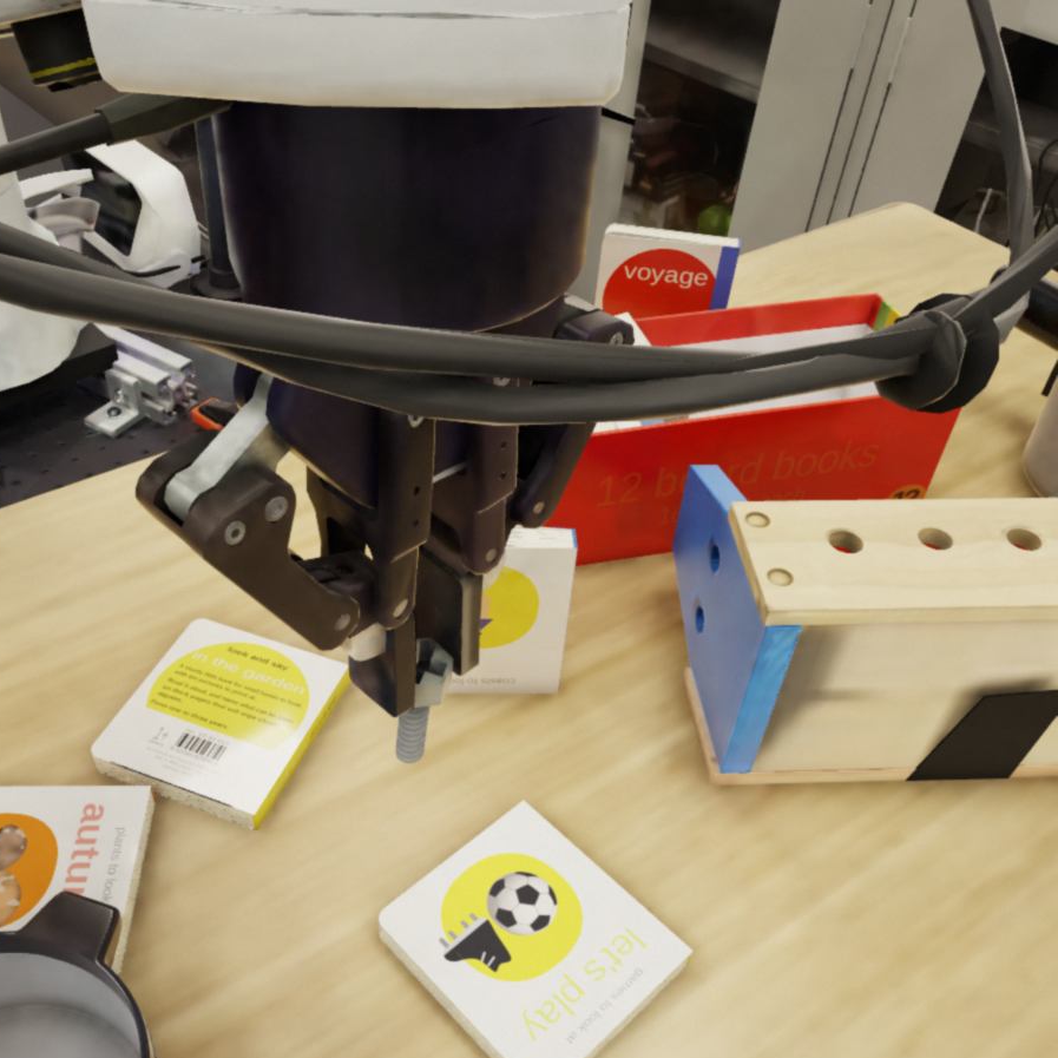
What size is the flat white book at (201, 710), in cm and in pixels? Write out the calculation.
Real span ≈ 9.2 cm
Edge pixels: (139, 687), (307, 749)
Span in pixels = √((307 - 139)² + (749 - 687)²) = 179 px
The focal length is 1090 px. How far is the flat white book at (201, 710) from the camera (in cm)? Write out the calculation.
Distance = focal length × real span / span in pixels = 1090 × 9.2 / 179 = 56.0 cm
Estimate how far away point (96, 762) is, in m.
0.52
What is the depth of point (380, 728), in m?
0.55
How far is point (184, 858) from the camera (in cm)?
48.9
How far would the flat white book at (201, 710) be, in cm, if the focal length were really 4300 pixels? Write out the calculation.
Distance = focal length × real span / span in pixels = 4300 × 9.2 / 179 = 221.0 cm
